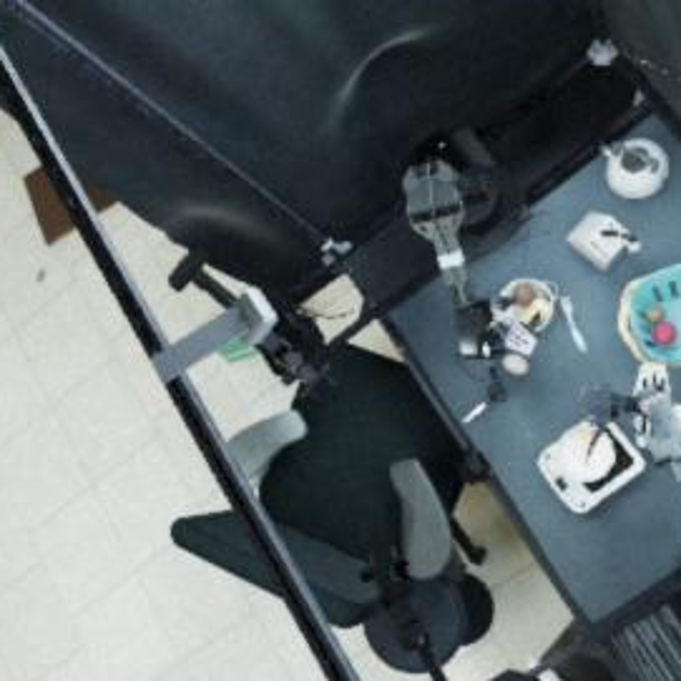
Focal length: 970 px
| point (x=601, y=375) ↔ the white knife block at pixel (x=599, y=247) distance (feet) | 0.9 |
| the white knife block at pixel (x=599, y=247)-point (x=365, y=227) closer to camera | white knife block at pixel (x=599, y=247) |
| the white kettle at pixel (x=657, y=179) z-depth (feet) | 6.8 |
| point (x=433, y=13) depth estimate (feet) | 5.9 |
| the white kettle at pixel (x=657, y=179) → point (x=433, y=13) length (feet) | 2.0 |
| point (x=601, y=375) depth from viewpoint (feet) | 6.8 |
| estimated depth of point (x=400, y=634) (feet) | 5.9 |
